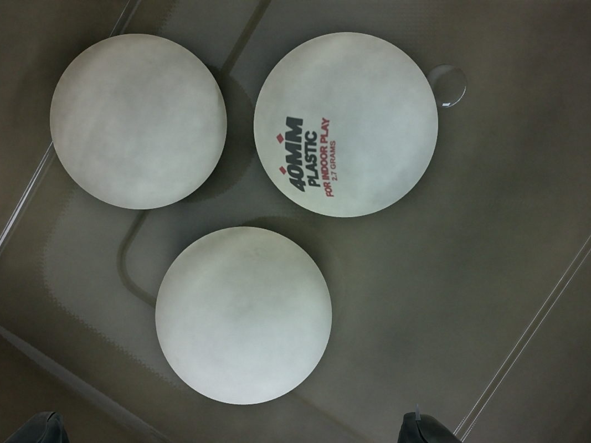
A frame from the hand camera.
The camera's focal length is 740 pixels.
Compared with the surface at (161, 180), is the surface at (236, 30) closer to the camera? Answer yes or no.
No
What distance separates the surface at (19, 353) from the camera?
200 mm
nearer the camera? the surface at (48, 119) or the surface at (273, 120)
The surface at (273, 120)
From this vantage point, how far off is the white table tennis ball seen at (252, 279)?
151 mm
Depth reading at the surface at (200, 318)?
150 mm
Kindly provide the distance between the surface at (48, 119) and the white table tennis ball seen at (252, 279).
78 mm
